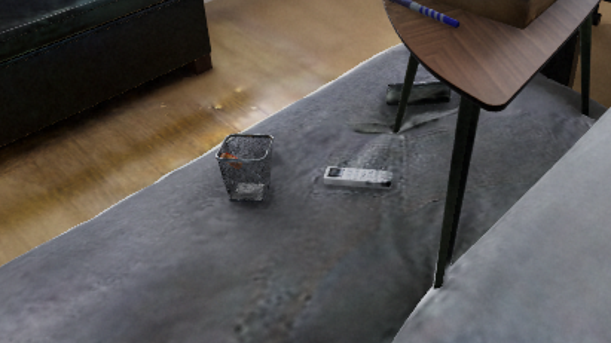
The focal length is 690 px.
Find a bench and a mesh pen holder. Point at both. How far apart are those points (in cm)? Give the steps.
Bench: at (57, 54), depth ≈ 209.9 cm
Mesh pen holder: at (256, 189), depth ≈ 135.8 cm
Offset in the image plane ≈ 81.8 cm
Depth offset = 209.9 - 135.8 = 74.1 cm
Total distance = √(offset in the image plane² + depth offset²) = √(81.8² + 74.1²) = 110.4 cm
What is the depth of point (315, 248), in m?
1.269
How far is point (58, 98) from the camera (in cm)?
216.7
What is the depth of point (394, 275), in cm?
122.2
